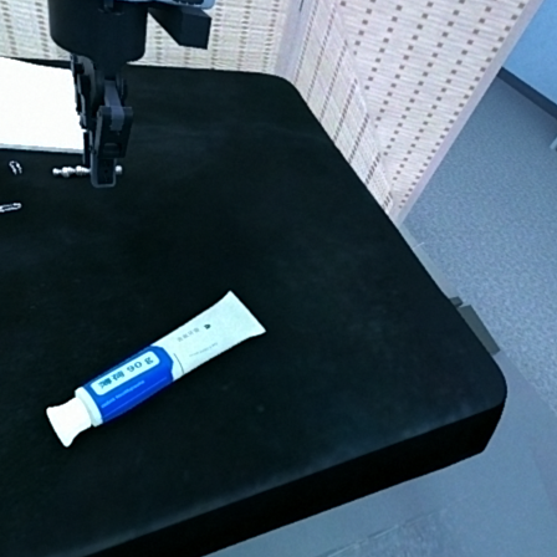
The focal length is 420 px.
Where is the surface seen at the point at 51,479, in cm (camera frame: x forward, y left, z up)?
(31.1, 16.5, -14.5)

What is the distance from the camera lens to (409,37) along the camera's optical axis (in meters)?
0.989

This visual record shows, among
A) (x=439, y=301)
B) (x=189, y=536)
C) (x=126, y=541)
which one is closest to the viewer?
(x=126, y=541)

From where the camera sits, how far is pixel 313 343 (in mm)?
438

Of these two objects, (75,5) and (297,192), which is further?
(297,192)

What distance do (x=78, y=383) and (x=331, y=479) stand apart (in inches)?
9.07

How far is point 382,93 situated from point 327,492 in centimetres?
101.5

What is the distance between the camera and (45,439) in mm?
326

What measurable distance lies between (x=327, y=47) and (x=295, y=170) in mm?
582

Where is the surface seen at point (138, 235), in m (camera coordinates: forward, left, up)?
(0.479, 0.160, 0.050)

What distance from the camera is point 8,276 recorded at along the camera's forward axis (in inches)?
16.07

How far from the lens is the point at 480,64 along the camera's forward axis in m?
1.010

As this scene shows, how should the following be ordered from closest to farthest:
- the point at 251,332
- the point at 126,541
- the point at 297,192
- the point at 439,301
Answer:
the point at 126,541
the point at 251,332
the point at 439,301
the point at 297,192

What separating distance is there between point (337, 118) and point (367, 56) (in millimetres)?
179

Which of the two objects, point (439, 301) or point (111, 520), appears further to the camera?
point (439, 301)

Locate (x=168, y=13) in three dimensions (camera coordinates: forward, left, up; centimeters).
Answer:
(34.8, 9.3, 22.6)

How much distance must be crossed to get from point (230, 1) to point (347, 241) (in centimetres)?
66.9

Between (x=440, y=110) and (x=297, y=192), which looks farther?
(x=440, y=110)

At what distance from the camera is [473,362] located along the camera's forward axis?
18.49 inches

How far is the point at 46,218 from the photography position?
466mm

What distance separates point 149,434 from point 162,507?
55 mm

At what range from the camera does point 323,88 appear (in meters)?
1.107

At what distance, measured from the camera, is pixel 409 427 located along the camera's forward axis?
402mm
